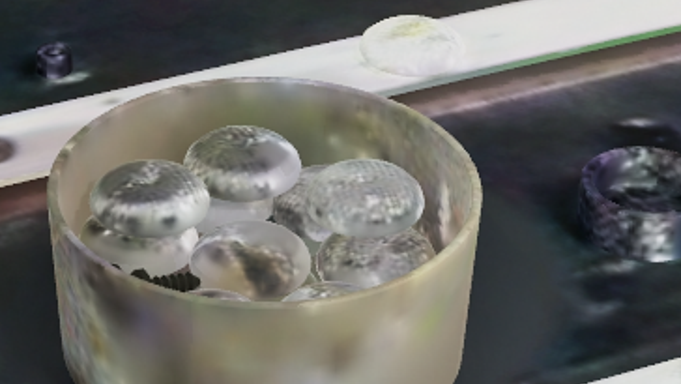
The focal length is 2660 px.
> The spot at (547, 197) to the spot at (537, 300), how far in inches? No need to be exact.
Around 1 inch
> Depth estimate for the clear lens at (378, 184), please. Answer in inches. No need to be exact.
Around 14 inches
> What's the straight distance from the clear lens at (378, 184) over to the spot at (2, 362) in inches? No need to be exact.
Around 2 inches
> How far is the spot at (547, 197) from me, looking through this camera in inches? No need to be exact.
Around 15 inches
> How far are the spot at (350, 139) and the spot at (289, 313) from each other in inches? No need to be exact.
Around 2 inches
